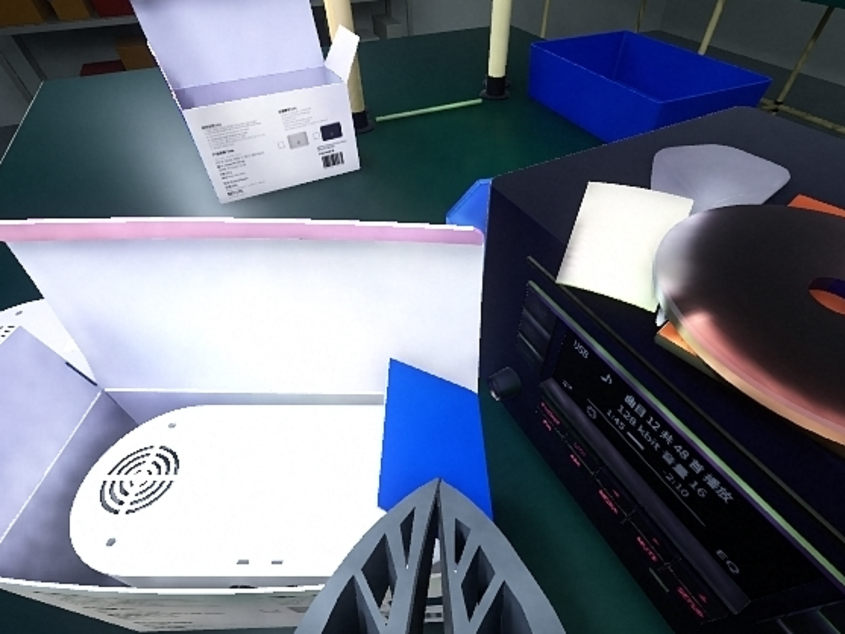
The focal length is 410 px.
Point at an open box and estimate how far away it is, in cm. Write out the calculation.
Pixel: (261, 26)
Edge pixels: (173, 95), (356, 49)
Size in pixels = √((356 - 173)² + (95 - 49)²) = 189 px
True size ≈ 20.6 cm
Depth = focal length · true size / size in pixels = 410 · 20.6 / 189 = 44.7 cm
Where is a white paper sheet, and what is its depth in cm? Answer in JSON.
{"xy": [613, 263], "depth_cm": 15.3}
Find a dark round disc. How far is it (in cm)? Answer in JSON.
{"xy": [757, 295], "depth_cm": 13.0}
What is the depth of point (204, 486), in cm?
16.2
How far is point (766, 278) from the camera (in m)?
0.136
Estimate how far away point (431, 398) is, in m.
0.163
